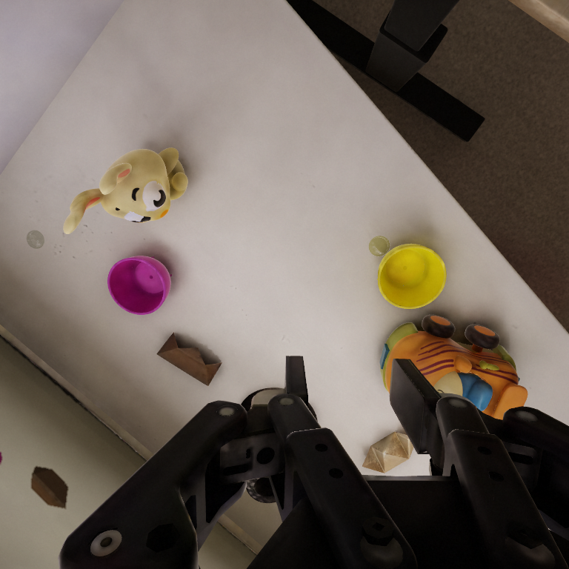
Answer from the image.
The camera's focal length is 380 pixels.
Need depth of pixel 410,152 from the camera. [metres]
around 0.333 metres
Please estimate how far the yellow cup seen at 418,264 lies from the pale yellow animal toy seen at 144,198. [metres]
around 0.249 metres
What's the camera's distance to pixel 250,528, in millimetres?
around 499 millimetres
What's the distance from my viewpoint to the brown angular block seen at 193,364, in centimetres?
around 40.2 centimetres
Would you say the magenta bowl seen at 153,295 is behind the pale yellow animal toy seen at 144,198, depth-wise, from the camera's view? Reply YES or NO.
YES
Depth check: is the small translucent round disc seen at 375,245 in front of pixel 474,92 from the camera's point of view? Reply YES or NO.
YES
